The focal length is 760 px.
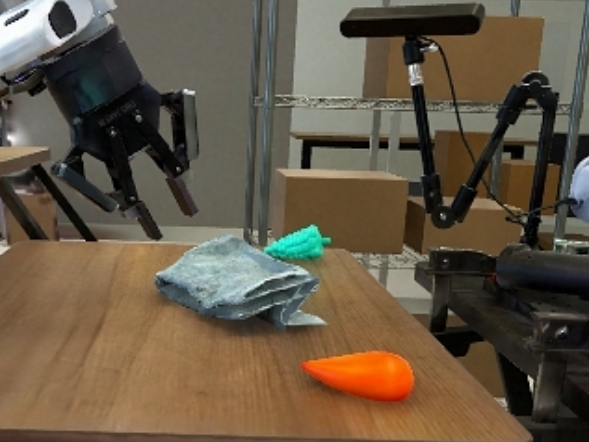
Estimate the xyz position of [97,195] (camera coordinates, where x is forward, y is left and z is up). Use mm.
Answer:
(620, 163, 21)

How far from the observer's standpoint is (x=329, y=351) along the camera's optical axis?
0.606 m

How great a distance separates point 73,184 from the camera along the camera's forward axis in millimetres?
608

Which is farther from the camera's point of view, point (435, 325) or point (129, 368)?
point (435, 325)

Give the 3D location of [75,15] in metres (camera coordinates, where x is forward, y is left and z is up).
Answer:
(0.553, 0.160, 0.149)

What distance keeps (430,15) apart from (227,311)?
507 millimetres

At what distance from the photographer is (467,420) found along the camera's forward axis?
19.11 inches

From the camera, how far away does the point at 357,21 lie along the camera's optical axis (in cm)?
101.4

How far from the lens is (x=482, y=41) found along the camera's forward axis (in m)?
2.026

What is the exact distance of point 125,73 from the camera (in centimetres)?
60.3

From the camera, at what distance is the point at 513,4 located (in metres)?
2.412

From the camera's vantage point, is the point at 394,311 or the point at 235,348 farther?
the point at 394,311

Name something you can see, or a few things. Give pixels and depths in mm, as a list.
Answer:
- orange carrot shaped toy (383, 383): 502 mm
- green bumpy toy (309, 246): 951 mm
- light blue towel (201, 272): 723 mm

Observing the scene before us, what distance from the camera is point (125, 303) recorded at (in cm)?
71.5

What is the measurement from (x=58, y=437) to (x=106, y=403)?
49 millimetres

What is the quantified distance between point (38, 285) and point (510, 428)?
0.496 metres

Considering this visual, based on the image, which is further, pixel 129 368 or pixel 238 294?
pixel 238 294

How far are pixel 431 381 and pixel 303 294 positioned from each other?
148 mm
